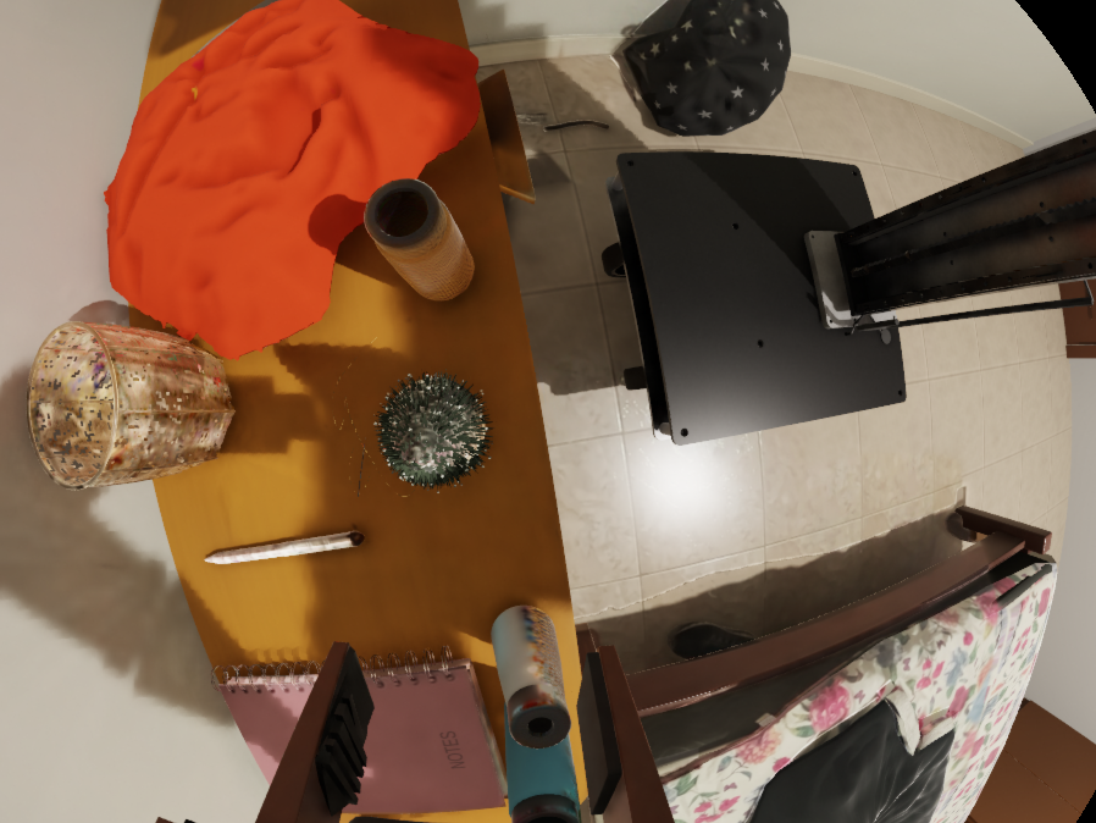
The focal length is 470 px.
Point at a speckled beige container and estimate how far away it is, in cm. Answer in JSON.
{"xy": [191, 416], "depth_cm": 23.3}
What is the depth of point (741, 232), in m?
0.633
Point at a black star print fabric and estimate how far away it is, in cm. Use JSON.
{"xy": [747, 42], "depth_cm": 67.9}
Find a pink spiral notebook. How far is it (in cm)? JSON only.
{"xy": [426, 754], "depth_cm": 30.1}
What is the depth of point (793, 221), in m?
0.628
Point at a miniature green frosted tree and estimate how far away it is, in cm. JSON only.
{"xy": [426, 453], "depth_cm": 14.5}
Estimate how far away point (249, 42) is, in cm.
20.3
